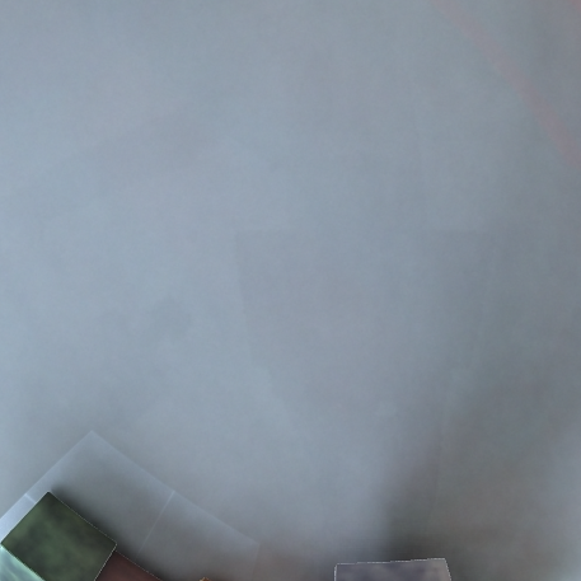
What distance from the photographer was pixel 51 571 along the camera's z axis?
0.061 m

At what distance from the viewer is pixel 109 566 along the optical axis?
0.241 ft

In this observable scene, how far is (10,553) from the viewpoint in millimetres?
59

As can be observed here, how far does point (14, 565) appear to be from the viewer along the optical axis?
0.194 ft

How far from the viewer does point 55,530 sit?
7.0 cm

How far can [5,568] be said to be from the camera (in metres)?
0.060

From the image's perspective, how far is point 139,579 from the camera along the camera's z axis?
7.5cm

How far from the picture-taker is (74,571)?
0.064m
